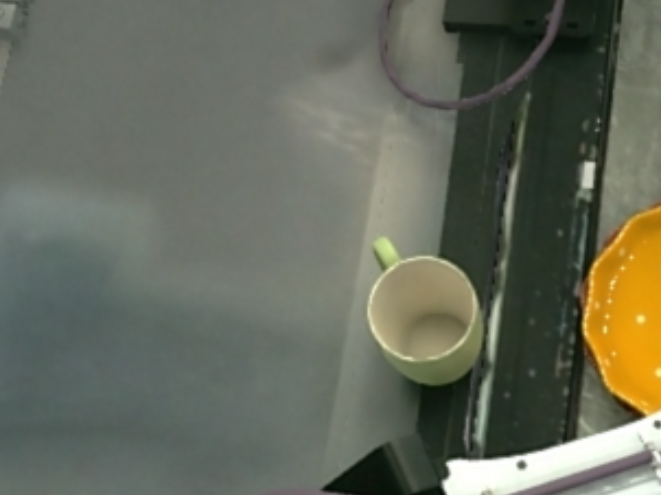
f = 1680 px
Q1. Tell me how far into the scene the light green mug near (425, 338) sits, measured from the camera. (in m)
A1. 1.33m.

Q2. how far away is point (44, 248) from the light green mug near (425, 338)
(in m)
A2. 0.35m.

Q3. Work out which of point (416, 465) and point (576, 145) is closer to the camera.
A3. Point (416, 465).

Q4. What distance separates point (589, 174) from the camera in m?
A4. 1.36m.

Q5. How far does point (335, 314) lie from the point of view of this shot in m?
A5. 1.36m.

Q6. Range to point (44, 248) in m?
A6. 1.44m.

